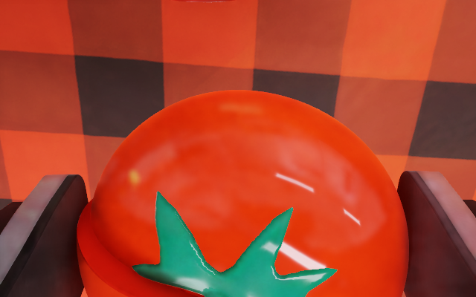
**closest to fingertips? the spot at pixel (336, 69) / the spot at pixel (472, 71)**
Looks like the spot at pixel (336, 69).

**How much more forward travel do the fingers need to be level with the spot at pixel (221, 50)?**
Around 13 centimetres forward.

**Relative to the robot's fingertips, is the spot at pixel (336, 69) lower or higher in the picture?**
In the picture, the spot at pixel (336, 69) appears higher than the robot's fingertips.

